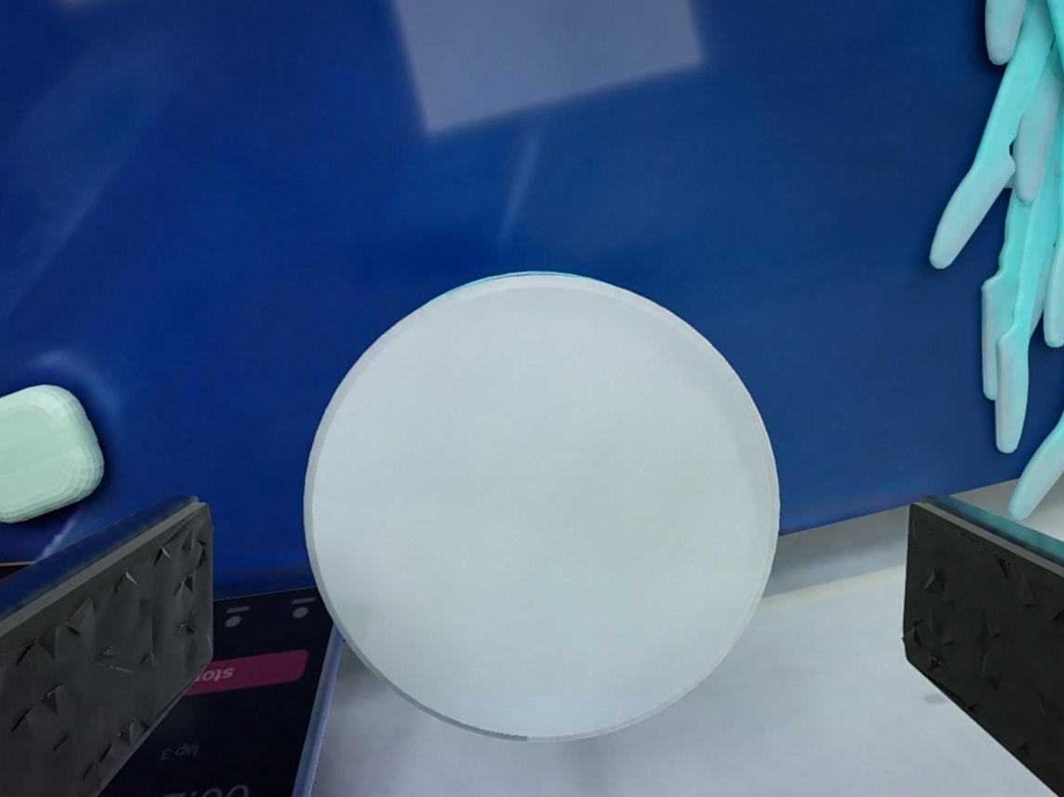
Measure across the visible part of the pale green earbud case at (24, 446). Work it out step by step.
True size ≈ 4.3 cm
Opposite edges: (6, 396), (48, 511)
Size in the image = √((48 − 6)² + (511 − 396)²) = 122 px
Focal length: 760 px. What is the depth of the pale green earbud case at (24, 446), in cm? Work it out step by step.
Distance = focal length × true size / size in the image = 760 × 4.3 / 122 = 26.8 cm
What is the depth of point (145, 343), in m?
0.275
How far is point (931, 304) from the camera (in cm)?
27.3
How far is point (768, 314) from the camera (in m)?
0.273
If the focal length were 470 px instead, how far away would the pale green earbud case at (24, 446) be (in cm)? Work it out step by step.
Distance = focal length × true size / size in the image = 470 × 4.3 / 122 = 16.6 cm
